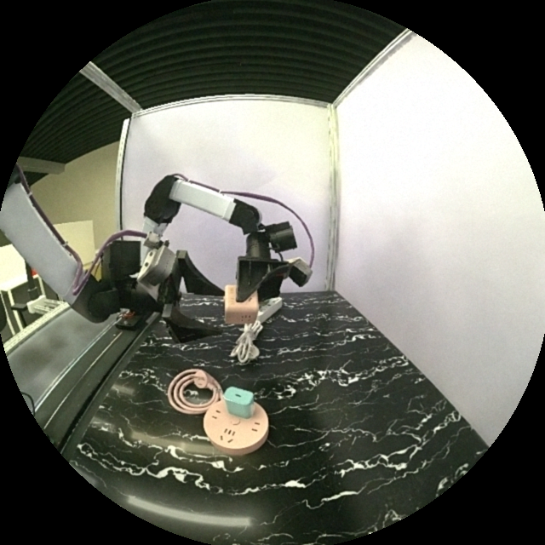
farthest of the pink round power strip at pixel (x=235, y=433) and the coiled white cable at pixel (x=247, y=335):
coiled white cable
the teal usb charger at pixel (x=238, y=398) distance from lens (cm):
23.2
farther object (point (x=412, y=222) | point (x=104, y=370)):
point (x=412, y=222)
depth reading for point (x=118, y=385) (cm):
26.8
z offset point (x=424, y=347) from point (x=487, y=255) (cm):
15.5
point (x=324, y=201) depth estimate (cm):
82.0
